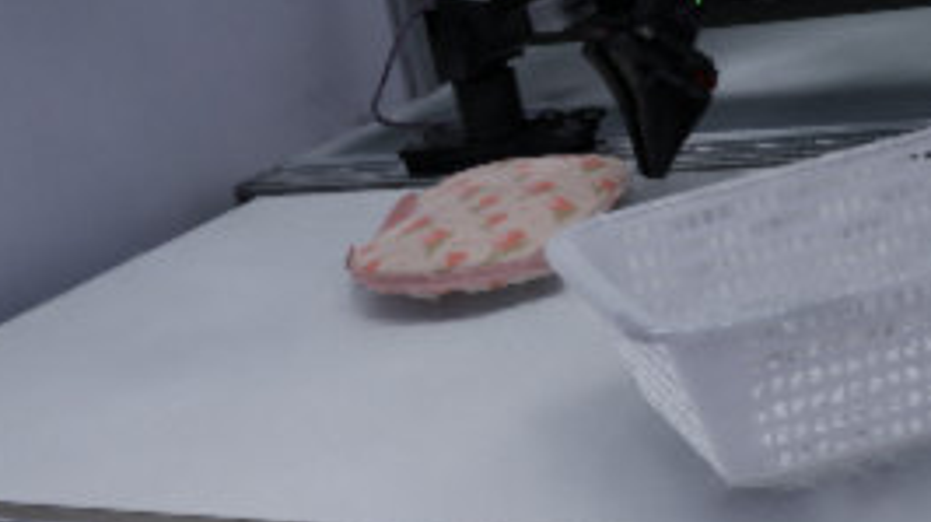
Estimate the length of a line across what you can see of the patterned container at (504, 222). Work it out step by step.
Real size ≈ 23.2 cm
Endpoints: (346, 258), (619, 197)
Size in the image = sqrt((619 - 346)^2 + (258 - 197)^2) = 280 px
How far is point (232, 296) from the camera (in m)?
1.688
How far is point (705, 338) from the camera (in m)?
0.992
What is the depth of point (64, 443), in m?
1.412
